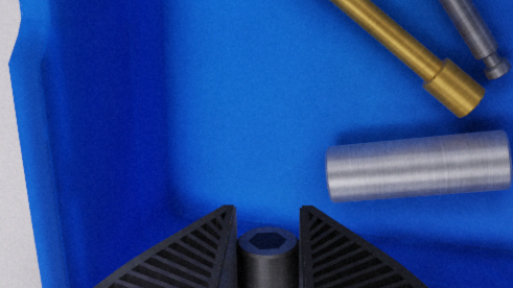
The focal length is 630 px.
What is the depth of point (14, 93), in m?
0.20
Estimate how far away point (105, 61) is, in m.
0.23
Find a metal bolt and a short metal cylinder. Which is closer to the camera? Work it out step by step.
Metal bolt: pixel (267, 262), depth ~ 14.4 cm
Short metal cylinder: pixel (460, 161), depth ~ 24.4 cm
Depths: 14.4 < 24.4
Closer: metal bolt
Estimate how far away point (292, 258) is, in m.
0.15
